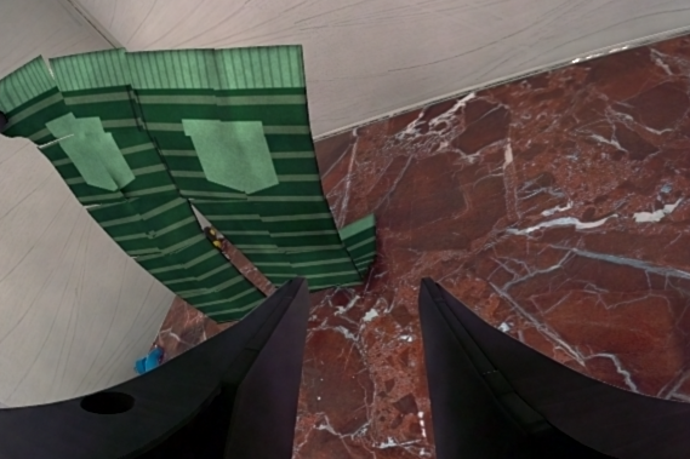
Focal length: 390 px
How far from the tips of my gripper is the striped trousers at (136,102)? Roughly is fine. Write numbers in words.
Eleven inches.
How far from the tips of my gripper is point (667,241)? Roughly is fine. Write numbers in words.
Fourteen inches.
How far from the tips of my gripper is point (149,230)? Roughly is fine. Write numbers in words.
Fourteen inches.
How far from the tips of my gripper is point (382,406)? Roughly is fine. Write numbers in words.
Fourteen inches.
